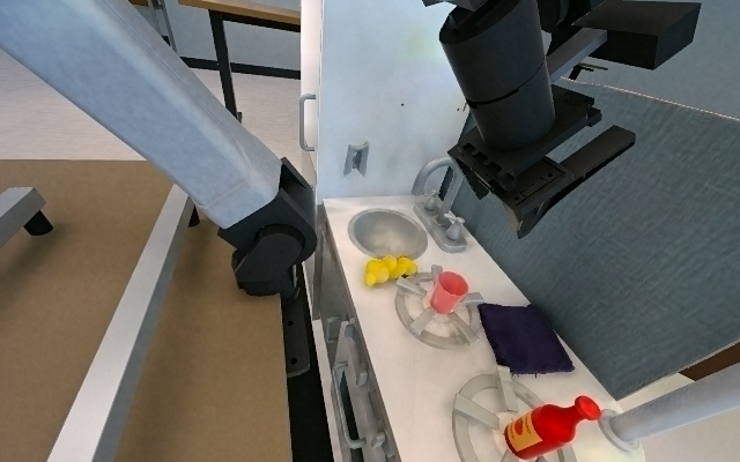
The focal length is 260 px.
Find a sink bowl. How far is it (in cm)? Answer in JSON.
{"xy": [396, 240], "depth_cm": 58.8}
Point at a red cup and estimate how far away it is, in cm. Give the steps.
Position in the image: (443, 300)
Endpoints: (432, 307), (460, 276)
Size in the image = √((460 − 432)² + (307 − 276)²) = 42 px
Real size ≈ 6.1 cm
Depth = focal length × real size ÷ size in the image = 260 × 6.1 ÷ 42 = 37.8 cm
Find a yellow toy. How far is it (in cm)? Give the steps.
Position in the image: (407, 267)
Endpoints: (366, 274), (411, 262)
Size in the image = √((411 − 366)² + (274 − 262)²) = 47 px
Real size ≈ 7.9 cm
Depth = focal length × real size ÷ size in the image = 260 × 7.9 ÷ 47 = 43.7 cm
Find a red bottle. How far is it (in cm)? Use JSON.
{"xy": [548, 418], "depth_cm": 23.1}
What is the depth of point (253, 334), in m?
0.237
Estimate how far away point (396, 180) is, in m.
0.612
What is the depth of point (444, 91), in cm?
50.7
